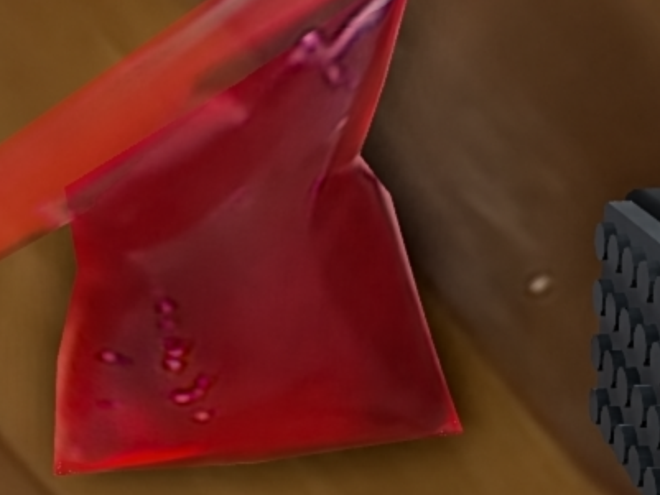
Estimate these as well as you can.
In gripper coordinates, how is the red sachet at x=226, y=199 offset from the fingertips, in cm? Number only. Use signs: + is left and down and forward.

(0.4, -0.9, 0.5)

